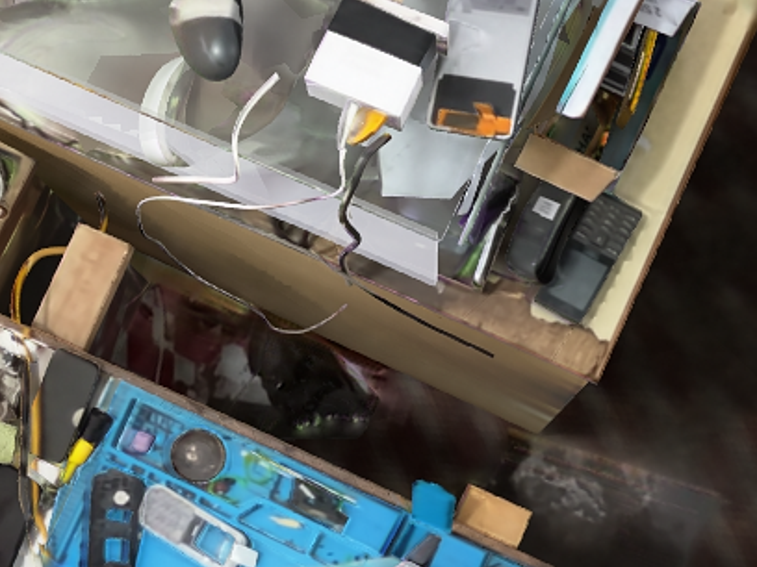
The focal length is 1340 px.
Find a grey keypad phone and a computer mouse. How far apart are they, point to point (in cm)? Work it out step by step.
Grey keypad phone: at (613, 219), depth ≈ 135.1 cm
Computer mouse: at (214, 54), depth ≈ 117.4 cm
Difference across the image ≈ 42.2 cm
Depth difference = 135.1 - 117.4 = 17.7 cm
Total distance = √(difference across the image² + depth difference²) = √(42.2² + 17.7²) = 45.8 cm
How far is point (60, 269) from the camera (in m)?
1.494
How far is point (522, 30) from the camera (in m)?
1.149
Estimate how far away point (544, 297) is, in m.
1.349
